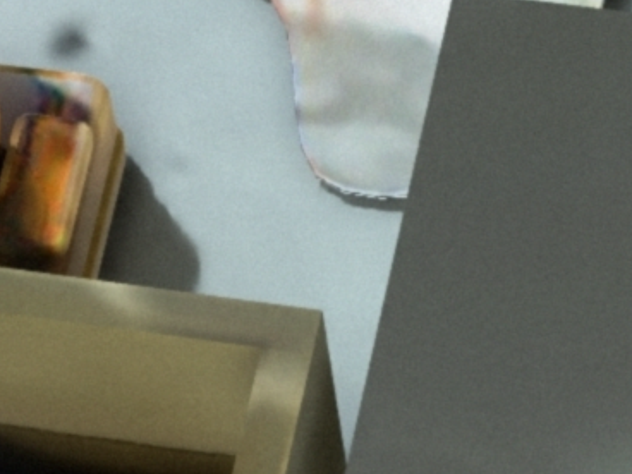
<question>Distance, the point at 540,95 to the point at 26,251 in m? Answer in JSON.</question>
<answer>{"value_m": 0.14}</answer>
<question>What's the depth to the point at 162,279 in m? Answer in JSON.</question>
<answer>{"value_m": 1.15}</answer>
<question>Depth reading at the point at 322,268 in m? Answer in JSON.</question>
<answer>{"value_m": 1.15}</answer>
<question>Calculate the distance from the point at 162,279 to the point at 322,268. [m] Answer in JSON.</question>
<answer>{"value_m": 0.04}</answer>
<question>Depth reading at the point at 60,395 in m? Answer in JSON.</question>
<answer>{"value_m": 1.08}</answer>
